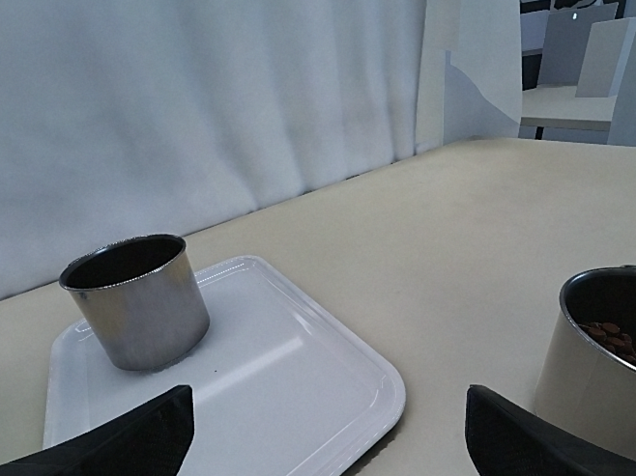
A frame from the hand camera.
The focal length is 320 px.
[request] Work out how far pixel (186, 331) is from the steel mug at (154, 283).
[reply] 50 mm
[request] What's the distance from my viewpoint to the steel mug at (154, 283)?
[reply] 225 mm
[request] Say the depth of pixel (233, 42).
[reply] 456 mm
